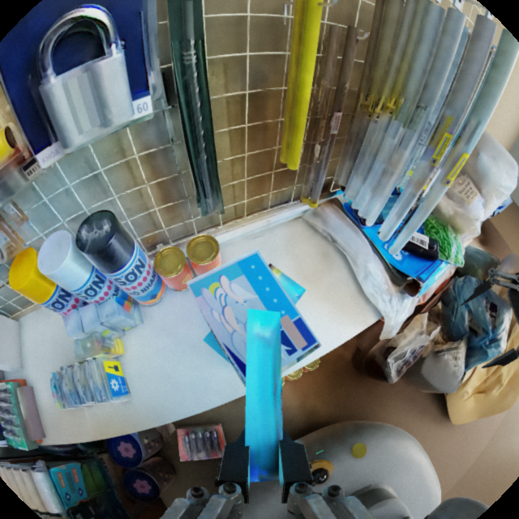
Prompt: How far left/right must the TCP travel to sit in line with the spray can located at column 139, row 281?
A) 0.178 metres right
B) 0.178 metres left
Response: B) 0.178 metres left

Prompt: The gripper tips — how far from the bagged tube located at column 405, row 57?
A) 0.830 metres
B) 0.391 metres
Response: B) 0.391 metres

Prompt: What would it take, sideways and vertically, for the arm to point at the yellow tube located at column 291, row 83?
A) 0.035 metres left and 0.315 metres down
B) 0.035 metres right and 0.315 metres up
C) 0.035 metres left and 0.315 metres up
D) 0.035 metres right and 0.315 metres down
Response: B) 0.035 metres right and 0.315 metres up

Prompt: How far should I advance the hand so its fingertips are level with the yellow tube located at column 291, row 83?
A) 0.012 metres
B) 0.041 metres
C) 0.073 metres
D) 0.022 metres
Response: C) 0.073 metres

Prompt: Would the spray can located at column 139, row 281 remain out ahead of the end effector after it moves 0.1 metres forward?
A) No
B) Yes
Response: B) Yes

